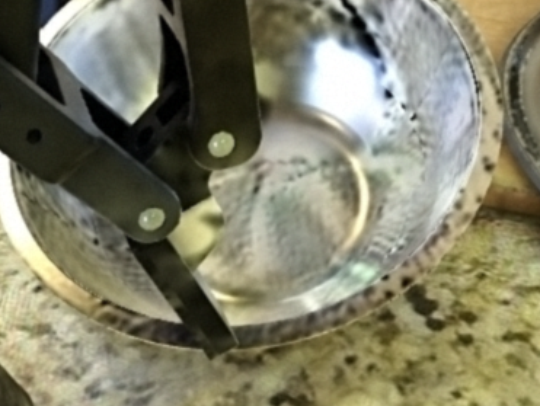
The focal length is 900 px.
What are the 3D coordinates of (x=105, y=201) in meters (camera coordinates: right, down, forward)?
(-0.030, 0.000, 0.165)

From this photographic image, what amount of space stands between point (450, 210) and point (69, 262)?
0.098 m

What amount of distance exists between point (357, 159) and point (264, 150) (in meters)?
0.030

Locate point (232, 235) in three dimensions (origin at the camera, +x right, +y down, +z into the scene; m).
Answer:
(-0.012, 0.010, 0.278)

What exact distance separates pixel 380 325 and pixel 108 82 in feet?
0.369

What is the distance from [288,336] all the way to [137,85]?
11.8cm

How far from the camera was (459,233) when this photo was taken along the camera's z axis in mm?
215

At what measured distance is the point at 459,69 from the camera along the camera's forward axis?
0.247 m

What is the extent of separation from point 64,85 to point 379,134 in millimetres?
137

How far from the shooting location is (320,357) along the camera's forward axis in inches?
9.76

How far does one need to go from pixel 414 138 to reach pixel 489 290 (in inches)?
1.98

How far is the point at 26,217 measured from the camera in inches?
9.18

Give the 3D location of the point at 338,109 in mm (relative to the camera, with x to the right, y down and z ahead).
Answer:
(22, -30, 292)

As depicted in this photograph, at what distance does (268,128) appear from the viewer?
11.70 inches

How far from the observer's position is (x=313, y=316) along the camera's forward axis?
0.684 feet

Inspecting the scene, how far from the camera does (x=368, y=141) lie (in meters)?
0.285

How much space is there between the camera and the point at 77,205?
26.7cm

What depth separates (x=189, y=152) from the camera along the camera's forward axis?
168 millimetres
